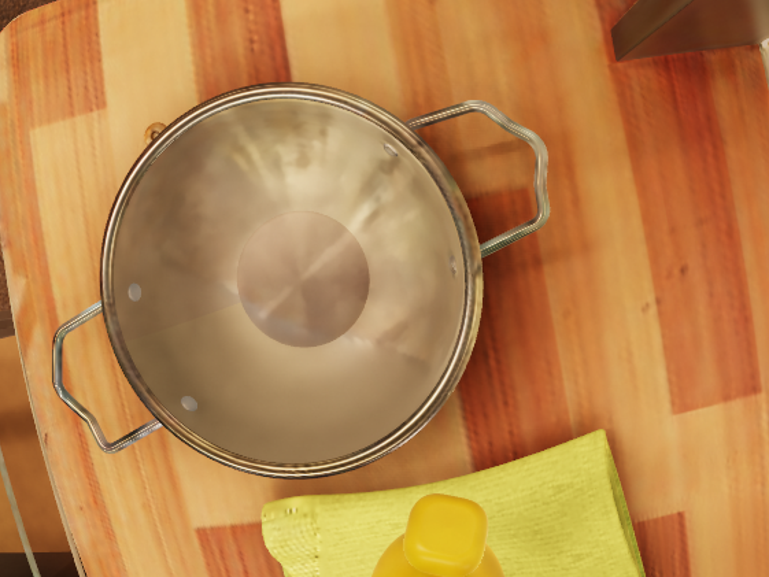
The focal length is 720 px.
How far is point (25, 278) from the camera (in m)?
0.197
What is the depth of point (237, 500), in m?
0.198
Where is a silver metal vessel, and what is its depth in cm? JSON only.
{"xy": [254, 335], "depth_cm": 19.6}
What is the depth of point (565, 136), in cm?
19.6
